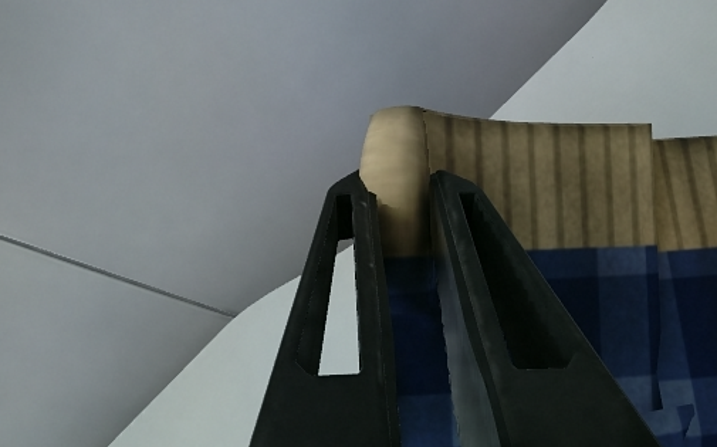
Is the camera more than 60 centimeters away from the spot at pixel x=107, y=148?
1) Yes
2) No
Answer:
2
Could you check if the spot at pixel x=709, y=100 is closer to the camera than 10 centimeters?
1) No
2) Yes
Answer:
1
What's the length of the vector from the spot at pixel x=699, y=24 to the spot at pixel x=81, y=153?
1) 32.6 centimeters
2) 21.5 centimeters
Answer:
1
